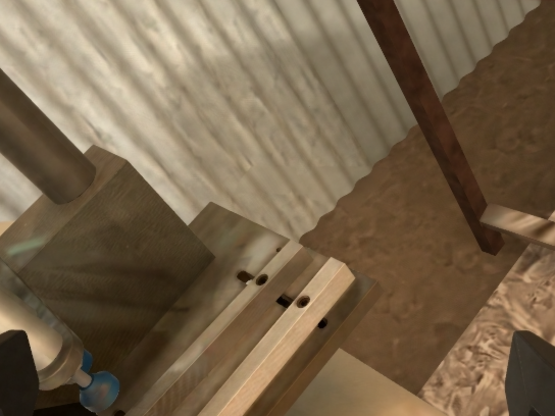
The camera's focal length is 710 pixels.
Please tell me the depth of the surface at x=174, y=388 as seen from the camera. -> 53.6 cm.
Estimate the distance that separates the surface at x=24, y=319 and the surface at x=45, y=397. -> 19.4 cm.
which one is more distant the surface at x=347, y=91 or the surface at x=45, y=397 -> The surface at x=347, y=91.
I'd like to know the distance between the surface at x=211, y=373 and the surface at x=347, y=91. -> 159.2 cm.
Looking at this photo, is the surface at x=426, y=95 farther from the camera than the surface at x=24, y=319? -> Yes.
